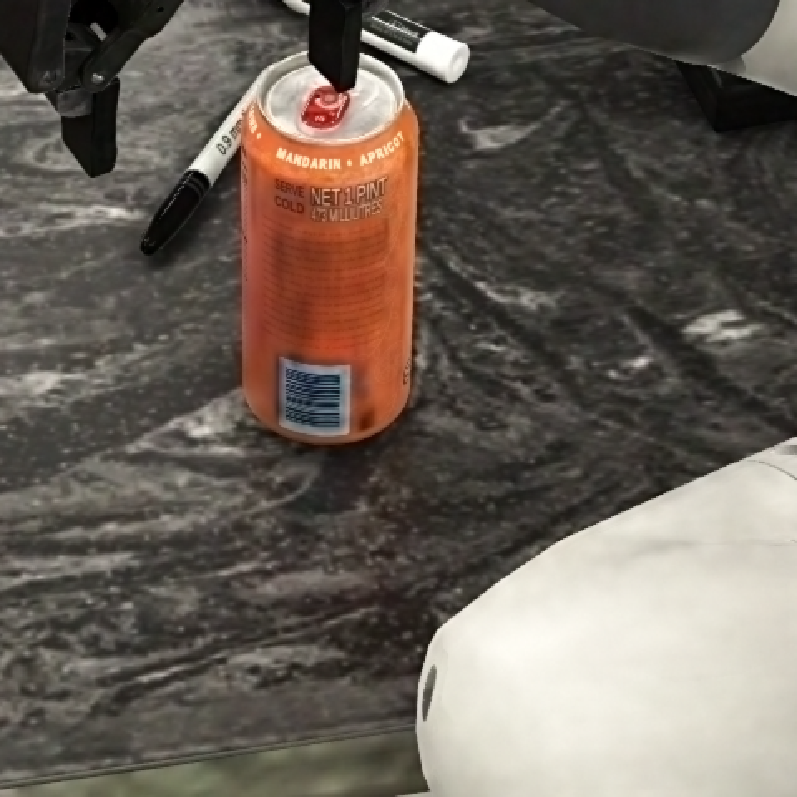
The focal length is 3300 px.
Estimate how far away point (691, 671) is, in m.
0.92
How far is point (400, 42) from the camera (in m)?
1.47
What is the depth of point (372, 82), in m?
1.23
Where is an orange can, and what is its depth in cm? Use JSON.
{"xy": [314, 334], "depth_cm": 125.9}
